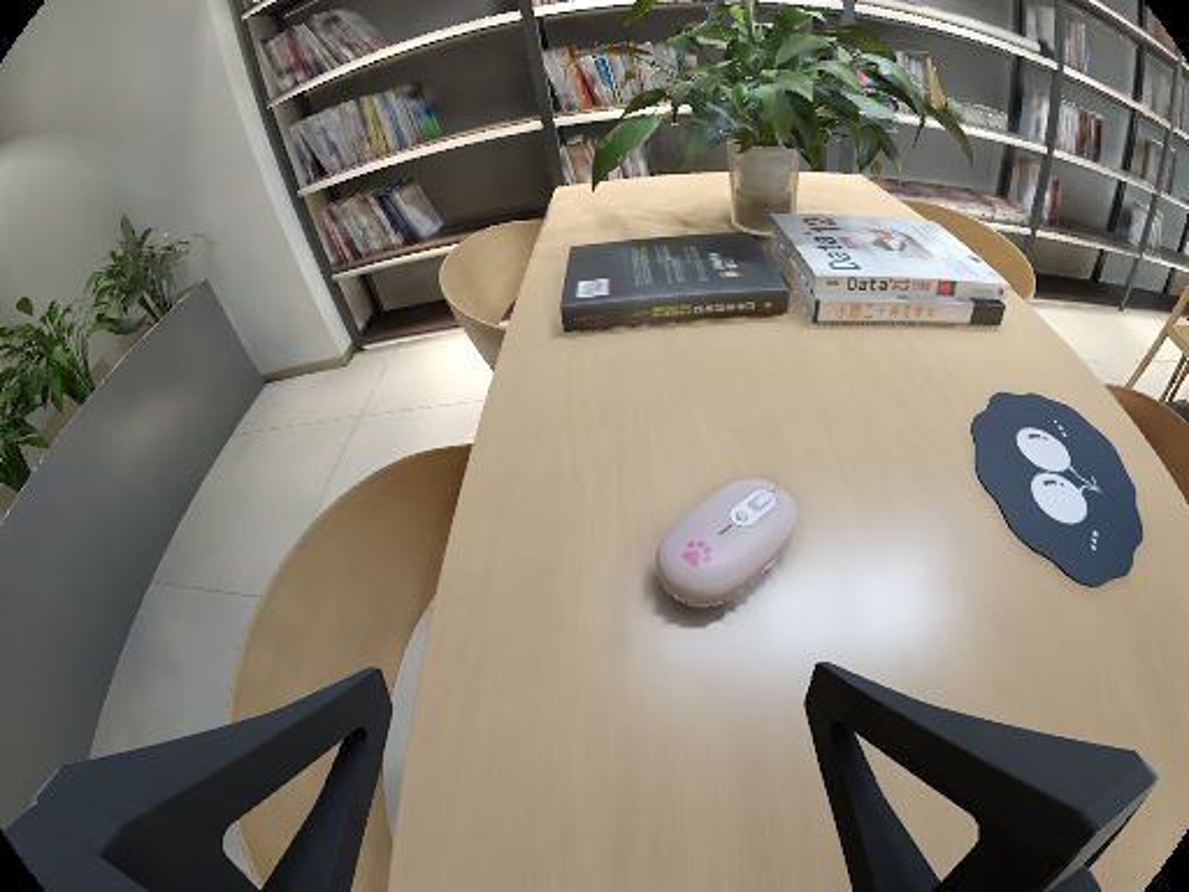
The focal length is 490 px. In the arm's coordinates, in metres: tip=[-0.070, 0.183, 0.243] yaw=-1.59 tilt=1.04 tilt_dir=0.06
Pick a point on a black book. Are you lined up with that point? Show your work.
Black book: at (597, 300)
Going straight down, the gripper lands at: (640, 774)
Error right in the picture ≈ -0.013 m
Error up in the picture ≈ 0.424 m
Picture right, in the arm's axes = (cos(yaw), sin(yaw)) = (cos(-1.59), sin(-1.59)) = (-0.019, -1.000)
Picture up, in the arm's axes = (-sin(yaw), cos(yaw)) = (1.000, -0.019)
Move = error right × picture right + error up × picture up = -0.013 × (-0.019, -1.000) + 0.424 × (1.000, -0.019) = (0.424, 0.005) m
Target = tip + move = (-0.070, 0.183) + (0.424, 0.005) = (0.354, 0.188) m
Length of the move = √(0.424² + 0.005²) = 0.424 m
Lined up (within 0.02 m)? 0.424 ≥ 0.02, so no
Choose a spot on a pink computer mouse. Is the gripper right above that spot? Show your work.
Pink computer mouse: at (751, 542)
Going straight down, the gripper lands at: (640, 774)
Error right in the picture ≈ 0.074 m
Error up in the picture ≈ 0.122 m
Picture right, in the arm's axes = (cos(yaw), sin(yaw)) = (cos(-1.59), sin(-1.59)) = (-0.019, -1.000)
Picture up, in the arm's axes = (-sin(yaw), cos(yaw)) = (1.000, -0.019)
Move = error right × picture right + error up × picture up = 0.074 × (-0.019, -1.000) + 0.122 × (1.000, -0.019) = (0.121, -0.076) m
Target = tip + move = (-0.070, 0.183) + (0.121, -0.076) = (0.051, 0.107) m
Length of the move = √(0.121² + (-0.076)²) = 0.143 m
Lined up (within 0.02 m)? 0.143 ≥ 0.02, so no
